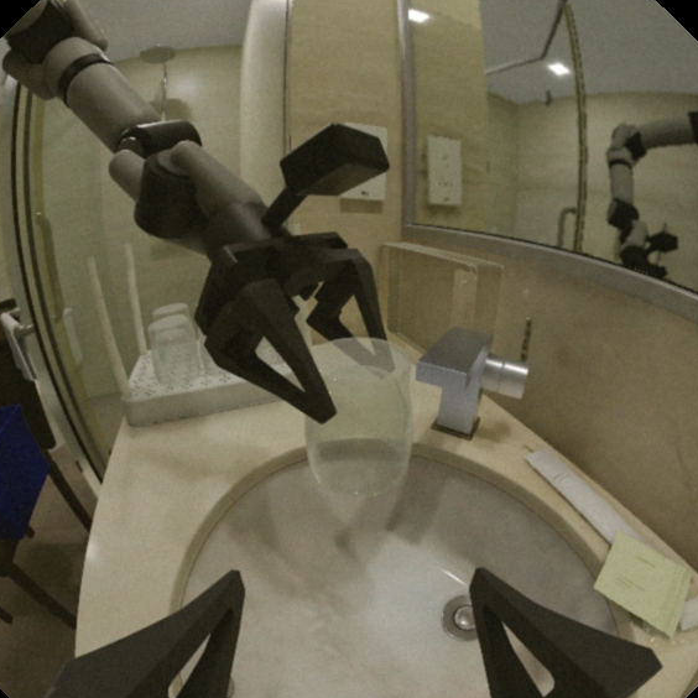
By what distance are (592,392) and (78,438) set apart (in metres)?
0.91

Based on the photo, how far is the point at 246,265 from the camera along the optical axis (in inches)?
6.91

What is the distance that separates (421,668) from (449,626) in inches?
2.49

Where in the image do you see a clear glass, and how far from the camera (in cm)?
[381,379], 16.4 cm

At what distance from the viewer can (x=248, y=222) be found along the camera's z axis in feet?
0.62

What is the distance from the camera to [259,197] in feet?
0.67

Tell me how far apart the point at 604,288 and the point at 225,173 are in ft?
1.14

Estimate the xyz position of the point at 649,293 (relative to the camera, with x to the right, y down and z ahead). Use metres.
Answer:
(0.270, -0.054, 0.205)

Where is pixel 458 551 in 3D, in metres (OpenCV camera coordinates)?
(0.142, 0.259, 0.351)

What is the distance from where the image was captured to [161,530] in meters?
0.24

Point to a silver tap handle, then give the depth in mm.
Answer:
[499, 379], 324 mm

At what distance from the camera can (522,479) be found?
298 mm

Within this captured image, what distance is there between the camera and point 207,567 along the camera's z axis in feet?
0.80

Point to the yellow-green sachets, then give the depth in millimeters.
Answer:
(652, 576), 140 millimeters

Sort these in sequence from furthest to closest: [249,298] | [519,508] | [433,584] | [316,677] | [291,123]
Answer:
[291,123]
[433,584]
[519,508]
[316,677]
[249,298]

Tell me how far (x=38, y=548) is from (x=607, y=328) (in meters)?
1.81

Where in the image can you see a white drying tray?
(215,399)

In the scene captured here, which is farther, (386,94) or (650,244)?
(386,94)

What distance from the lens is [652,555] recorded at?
6.25 inches

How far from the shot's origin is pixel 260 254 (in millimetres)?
176

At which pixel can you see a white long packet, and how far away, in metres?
(561, 483), 0.275 metres

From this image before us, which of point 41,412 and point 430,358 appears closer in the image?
point 430,358

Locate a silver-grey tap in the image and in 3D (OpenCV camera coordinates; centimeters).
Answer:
[453, 352], at (9.3, 0.2, 28.3)
